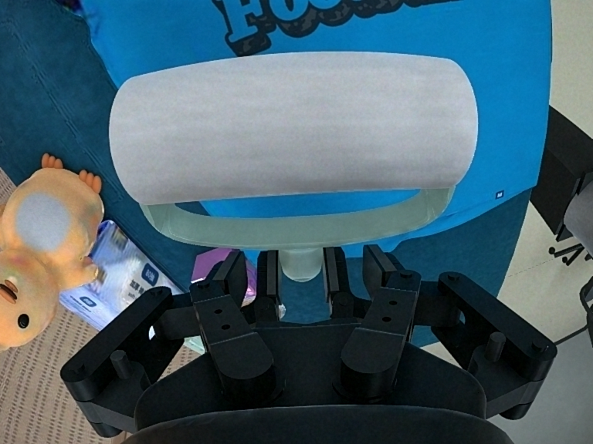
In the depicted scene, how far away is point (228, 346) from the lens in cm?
6.3

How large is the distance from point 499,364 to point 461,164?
0.189ft

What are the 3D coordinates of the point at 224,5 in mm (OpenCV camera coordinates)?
(-58, -175, 190)

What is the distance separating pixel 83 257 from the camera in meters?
0.269

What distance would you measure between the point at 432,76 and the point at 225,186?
0.062m

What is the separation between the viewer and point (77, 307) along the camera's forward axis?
1.032 ft

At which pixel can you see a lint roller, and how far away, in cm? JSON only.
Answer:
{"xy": [219, 116], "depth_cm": 6.6}

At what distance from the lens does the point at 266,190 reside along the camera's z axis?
81mm

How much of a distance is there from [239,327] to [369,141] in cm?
5.8

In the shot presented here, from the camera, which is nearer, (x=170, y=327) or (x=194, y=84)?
(x=194, y=84)

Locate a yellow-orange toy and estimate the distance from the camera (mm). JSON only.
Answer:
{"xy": [72, 206], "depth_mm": 264}

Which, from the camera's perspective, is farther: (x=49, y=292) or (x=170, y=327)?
(x=49, y=292)

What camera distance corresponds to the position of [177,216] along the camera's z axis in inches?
4.35

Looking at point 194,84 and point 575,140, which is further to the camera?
point 575,140

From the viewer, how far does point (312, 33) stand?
211 mm

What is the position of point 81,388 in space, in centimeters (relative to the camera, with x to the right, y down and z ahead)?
(-5.6, 4.4, 5.4)

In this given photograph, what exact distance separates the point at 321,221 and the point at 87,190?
1.036ft

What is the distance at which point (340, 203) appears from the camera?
344 millimetres

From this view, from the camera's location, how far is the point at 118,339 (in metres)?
0.074
